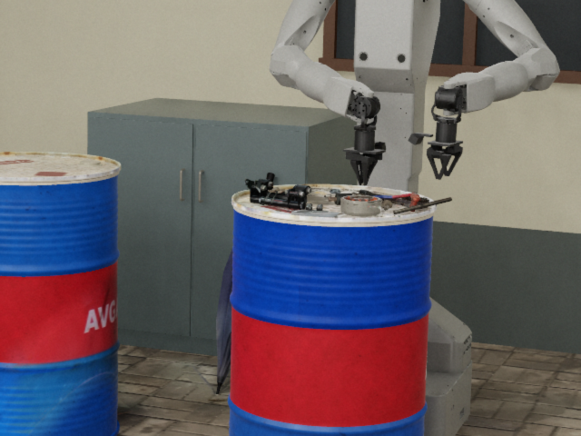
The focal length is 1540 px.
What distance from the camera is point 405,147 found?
4813 mm

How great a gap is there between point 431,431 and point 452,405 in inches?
6.05

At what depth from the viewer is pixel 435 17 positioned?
4971 mm

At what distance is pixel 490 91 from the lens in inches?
169.65

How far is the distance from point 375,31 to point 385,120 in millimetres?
286

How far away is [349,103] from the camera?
4344 millimetres

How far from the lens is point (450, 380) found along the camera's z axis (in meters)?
4.991

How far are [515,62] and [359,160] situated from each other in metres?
0.554

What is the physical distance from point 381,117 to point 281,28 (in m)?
0.424

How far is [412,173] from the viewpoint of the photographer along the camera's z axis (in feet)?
15.867

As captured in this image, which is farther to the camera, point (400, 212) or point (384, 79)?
point (384, 79)

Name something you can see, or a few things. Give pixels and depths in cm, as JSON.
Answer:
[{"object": "black shock absorber assembly", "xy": [259, 192], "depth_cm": 441.3}, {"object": "stator", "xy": [370, 208], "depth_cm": 428.8}]

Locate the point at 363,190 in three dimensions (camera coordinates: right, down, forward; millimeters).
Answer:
(220, -83, 4637)

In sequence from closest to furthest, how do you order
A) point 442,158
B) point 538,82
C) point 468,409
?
point 442,158 < point 538,82 < point 468,409

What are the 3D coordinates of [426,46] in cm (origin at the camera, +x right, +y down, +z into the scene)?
(43.0, -54.2, 487.9)

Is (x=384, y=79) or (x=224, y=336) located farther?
(x=224, y=336)

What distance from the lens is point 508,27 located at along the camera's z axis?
4599mm

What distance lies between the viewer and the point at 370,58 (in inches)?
186.62
